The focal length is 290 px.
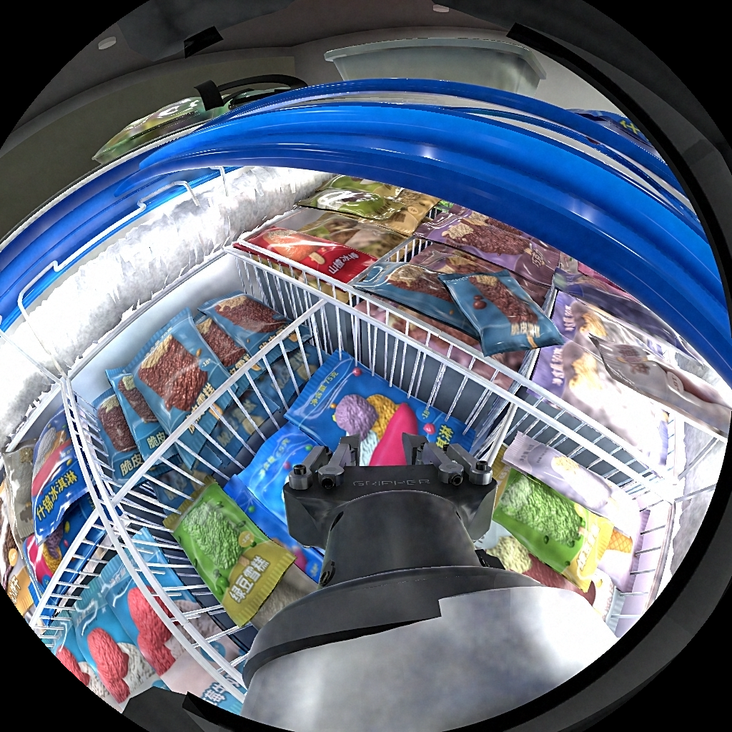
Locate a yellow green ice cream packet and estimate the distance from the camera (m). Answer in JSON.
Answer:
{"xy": [222, 533], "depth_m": 0.192}

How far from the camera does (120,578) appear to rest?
0.139m

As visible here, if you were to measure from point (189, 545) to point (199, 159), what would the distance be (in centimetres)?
27.4

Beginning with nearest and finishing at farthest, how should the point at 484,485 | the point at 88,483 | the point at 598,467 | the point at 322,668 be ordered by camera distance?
the point at 322,668 → the point at 484,485 → the point at 88,483 → the point at 598,467

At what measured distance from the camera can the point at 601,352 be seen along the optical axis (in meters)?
0.167

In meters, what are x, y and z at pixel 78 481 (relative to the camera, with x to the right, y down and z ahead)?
(-0.241, 0.097, 0.147)

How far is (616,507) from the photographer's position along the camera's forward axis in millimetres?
151

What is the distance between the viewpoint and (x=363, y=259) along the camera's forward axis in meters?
0.320

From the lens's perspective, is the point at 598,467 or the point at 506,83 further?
the point at 598,467

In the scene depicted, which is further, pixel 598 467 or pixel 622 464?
pixel 598 467

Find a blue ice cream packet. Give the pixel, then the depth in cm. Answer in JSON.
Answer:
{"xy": [66, 478], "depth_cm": 14.3}

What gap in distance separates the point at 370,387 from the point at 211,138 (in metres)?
0.249

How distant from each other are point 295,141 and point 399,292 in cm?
19.1

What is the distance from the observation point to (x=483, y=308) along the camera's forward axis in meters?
0.189

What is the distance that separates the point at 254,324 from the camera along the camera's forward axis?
0.325 meters

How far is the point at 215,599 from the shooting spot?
0.190 m

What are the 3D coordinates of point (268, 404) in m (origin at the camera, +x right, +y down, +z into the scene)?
(-0.104, 0.041, 0.300)

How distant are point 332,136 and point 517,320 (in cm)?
16.9

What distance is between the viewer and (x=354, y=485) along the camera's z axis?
117 millimetres
